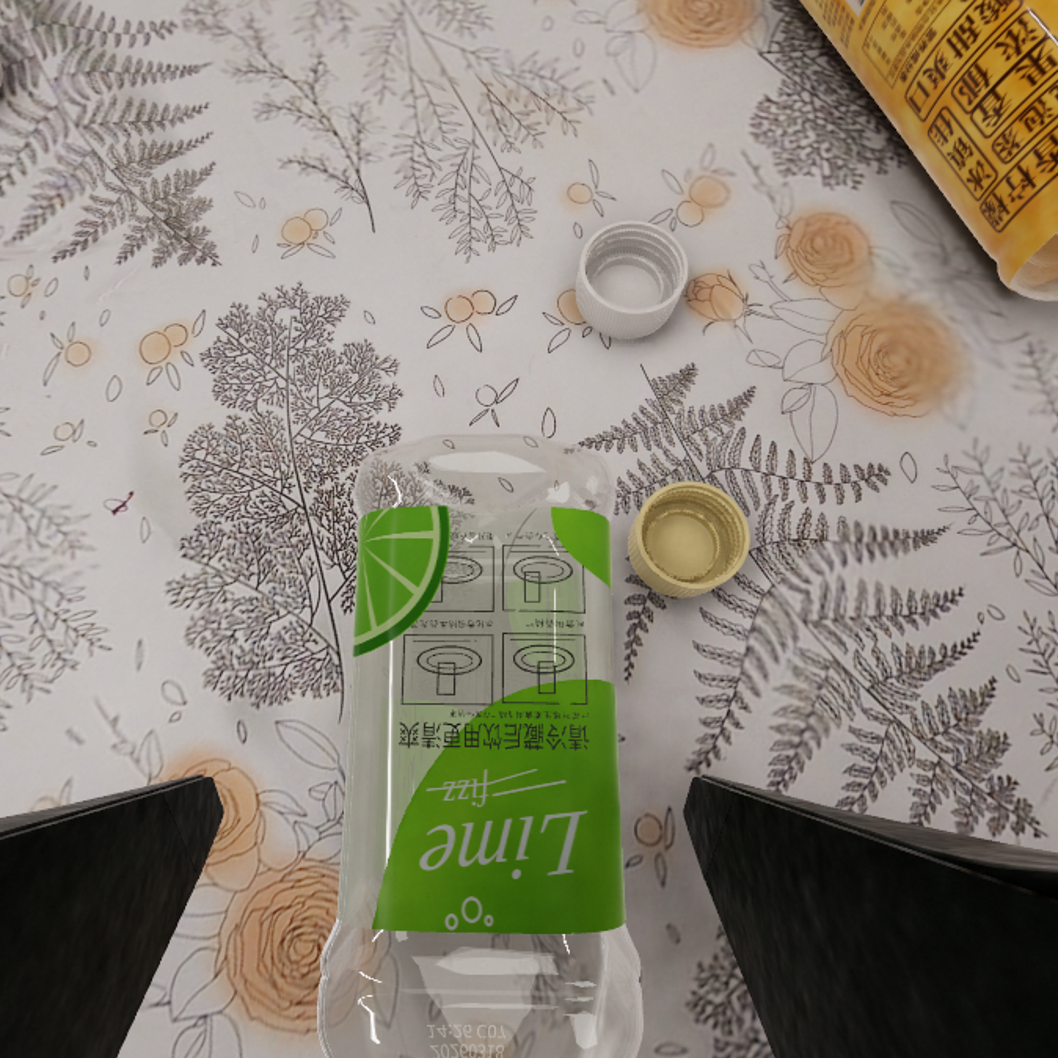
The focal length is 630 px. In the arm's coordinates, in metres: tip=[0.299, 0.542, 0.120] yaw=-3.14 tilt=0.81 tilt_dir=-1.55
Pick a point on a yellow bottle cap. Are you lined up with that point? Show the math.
Yellow bottle cap: pixel (671, 537)
Spot straight below the gripper: (457, 758)
Gap right in the picture ~ 0.061 m
Gap up in the picture ~ 0.062 m
Picture right, in the arm's axes = (cos(yaw), sin(yaw)) = (cos(-3.14), sin(-3.14)) = (-1.000, -0.002)
Picture up, in the arm's axes = (-sin(yaw), cos(yaw)) = (0.002, -1.000)
Move = gap right * picture right + gap up * picture up = 0.061 * (-1.000, -0.002) + 0.062 * (0.002, -1.000) = (-0.061, -0.062) m
Goal = tip + move = (0.299, 0.542) + (-0.061, -0.062) = (0.238, 0.480) m
Distance to move = sqrt((-0.061)**2 + (-0.062)**2) = 0.087 m
Lined up (within 0.02 m)? 0.087 >= 0.02, so no
